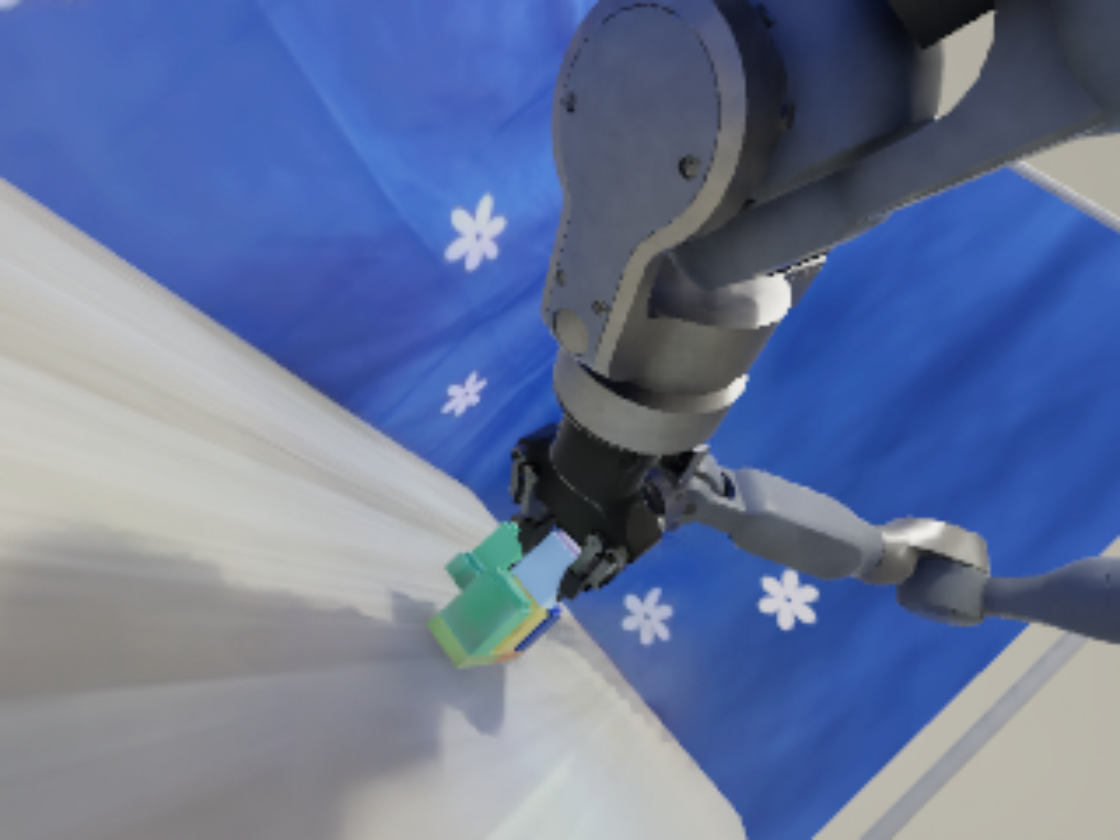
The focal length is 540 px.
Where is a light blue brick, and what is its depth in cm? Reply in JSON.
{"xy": [547, 565], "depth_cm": 36.0}
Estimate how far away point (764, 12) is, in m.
0.115
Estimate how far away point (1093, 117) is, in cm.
10.1
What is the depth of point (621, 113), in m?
0.125
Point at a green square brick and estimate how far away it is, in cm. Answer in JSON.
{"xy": [474, 628], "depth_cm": 31.3}
